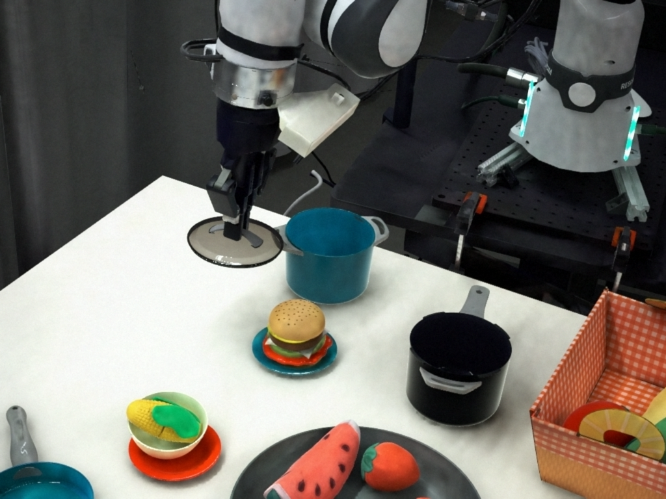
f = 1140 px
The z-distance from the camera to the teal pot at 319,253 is 1.51 meters.
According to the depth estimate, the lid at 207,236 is 1.32 meters from the camera.
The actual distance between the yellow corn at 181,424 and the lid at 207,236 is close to 0.25 meters.
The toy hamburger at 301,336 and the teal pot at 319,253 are 0.24 meters apart.
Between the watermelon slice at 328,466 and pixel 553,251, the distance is 0.53 meters.
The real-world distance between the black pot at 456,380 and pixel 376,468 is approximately 0.14 meters.
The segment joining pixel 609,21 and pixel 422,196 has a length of 0.34 meters.
